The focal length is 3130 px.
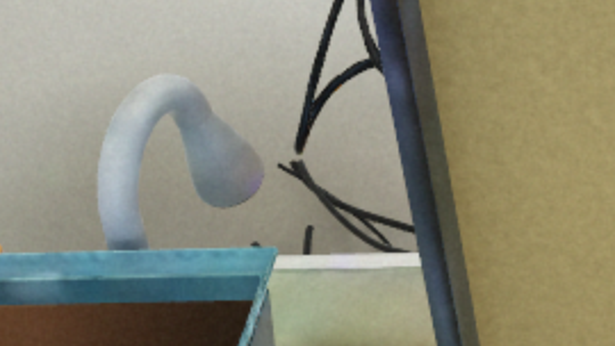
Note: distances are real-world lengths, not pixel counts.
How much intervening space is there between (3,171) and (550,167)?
5.165 feet

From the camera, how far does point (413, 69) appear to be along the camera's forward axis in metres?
1.342

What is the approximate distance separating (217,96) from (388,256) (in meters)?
1.211

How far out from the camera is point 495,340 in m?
1.462

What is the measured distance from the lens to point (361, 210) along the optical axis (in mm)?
2722

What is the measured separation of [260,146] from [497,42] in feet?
5.006

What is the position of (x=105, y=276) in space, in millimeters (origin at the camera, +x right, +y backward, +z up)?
(-97, -1506, -50)

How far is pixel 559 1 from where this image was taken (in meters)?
1.342

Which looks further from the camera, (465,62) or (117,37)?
(117,37)

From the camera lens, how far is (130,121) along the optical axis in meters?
1.506

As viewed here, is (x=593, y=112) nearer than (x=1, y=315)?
Yes

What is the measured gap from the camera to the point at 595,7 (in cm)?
134.0

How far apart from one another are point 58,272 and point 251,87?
146.0cm

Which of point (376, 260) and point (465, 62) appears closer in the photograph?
point (465, 62)

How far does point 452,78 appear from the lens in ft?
4.519

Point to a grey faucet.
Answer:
(215, 171)

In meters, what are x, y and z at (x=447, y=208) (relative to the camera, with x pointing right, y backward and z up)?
(0.063, -1.403, -0.016)

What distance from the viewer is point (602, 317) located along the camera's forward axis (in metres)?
1.439
